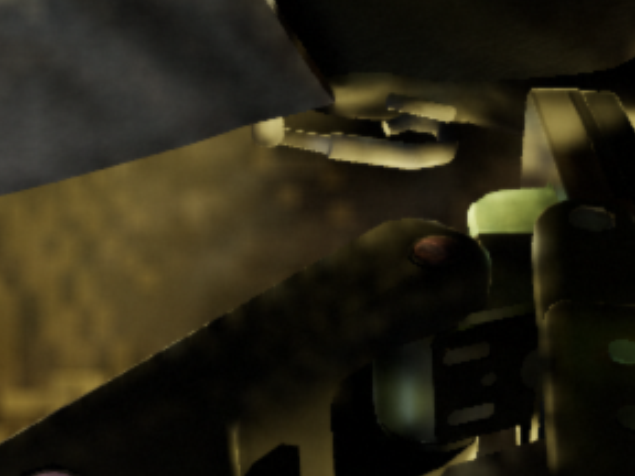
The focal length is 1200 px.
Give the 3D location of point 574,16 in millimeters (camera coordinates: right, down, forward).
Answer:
(30, -26, 139)

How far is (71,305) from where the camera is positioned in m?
0.19

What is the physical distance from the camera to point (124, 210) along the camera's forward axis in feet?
0.66

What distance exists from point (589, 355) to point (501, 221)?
0.136 ft

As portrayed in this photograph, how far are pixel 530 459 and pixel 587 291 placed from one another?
2.1 cm

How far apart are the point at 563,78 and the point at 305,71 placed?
0.227 ft

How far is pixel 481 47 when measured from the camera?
14.0cm

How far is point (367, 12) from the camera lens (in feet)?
0.42

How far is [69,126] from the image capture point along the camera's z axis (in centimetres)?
12.5

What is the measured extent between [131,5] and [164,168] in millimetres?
99

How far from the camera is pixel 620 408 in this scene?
3.61 inches

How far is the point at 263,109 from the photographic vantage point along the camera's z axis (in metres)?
0.14

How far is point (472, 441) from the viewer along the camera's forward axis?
130 mm

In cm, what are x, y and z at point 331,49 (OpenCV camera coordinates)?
(0.2, -2.1, 13.4)

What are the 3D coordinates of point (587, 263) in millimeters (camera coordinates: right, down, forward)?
(27, 3, 119)

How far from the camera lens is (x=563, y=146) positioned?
0.15 m
